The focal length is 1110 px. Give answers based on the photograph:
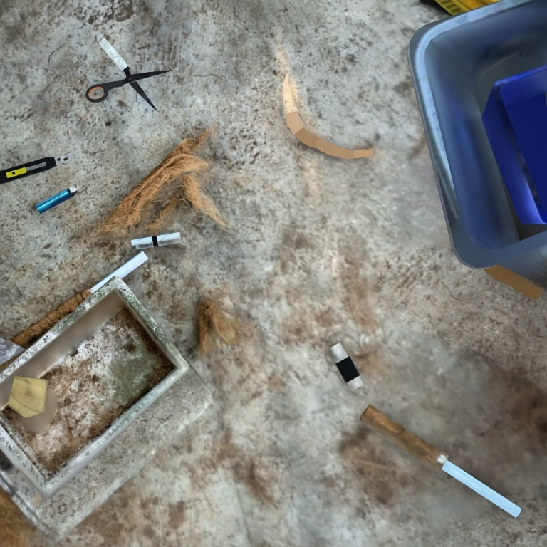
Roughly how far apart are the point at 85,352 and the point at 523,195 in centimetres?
83.1

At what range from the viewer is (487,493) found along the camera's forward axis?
2014 mm

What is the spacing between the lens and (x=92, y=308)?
2006 millimetres

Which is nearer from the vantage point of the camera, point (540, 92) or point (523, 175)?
point (523, 175)

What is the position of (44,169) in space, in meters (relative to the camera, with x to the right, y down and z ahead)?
(-0.420, -0.190, 2.043)

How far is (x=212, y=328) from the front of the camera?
202.6 centimetres

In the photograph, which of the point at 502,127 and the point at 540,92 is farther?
the point at 540,92

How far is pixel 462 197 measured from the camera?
1.85m

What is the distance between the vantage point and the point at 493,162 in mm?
2074

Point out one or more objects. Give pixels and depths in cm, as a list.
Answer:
- yellow sponge [25,387]: 197.4 cm
- rectangular trough [83,409]: 199.6 cm
- curved tan strip [343,152]: 206.5 cm
- black banded white cylinder [348,377]: 201.9 cm
- brown white rod [386,424]: 200.6 cm

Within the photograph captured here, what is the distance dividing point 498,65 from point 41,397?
104.6 cm

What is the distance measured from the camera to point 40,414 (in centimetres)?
199.1

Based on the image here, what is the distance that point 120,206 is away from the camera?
2.01 m

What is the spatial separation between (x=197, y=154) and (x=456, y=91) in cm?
48.4

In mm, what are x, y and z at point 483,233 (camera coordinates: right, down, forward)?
(360, -68, 1904)

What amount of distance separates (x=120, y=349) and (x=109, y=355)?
22 millimetres

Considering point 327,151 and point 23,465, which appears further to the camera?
point 327,151

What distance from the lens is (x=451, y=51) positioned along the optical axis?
1.94 m
